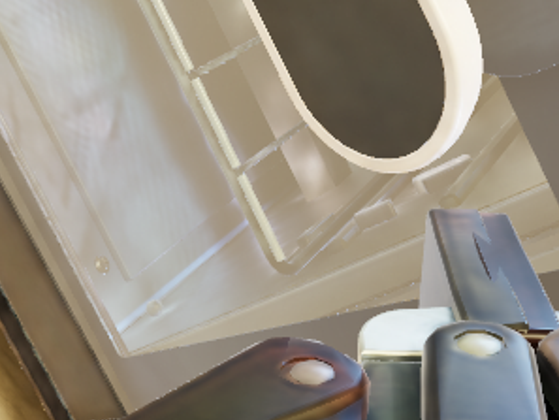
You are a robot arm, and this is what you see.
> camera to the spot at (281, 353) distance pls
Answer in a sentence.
The distance between the camera and the spot at (281, 353) comes out to 12.4 cm.
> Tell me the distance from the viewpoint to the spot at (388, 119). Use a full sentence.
From the lens, the spot at (388, 119) is about 12.9 cm away.
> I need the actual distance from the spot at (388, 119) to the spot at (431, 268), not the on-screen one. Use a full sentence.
The estimated distance from the spot at (431, 268) to the spot at (388, 119) is 3.9 cm.
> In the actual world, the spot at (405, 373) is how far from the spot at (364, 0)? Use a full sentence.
A string stretched from the spot at (405, 373) to the spot at (364, 0) would measure 4.0 cm.
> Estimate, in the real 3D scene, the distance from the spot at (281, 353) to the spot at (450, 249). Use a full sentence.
Measured point to point, the spot at (281, 353) and the spot at (450, 249) are 3.9 cm apart.
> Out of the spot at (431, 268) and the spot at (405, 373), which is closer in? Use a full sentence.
From the camera's viewpoint, the closer of the spot at (431, 268) and the spot at (405, 373) is the spot at (405, 373).
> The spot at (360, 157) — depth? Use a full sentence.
The camera is separated from the spot at (360, 157) by 13.4 cm.
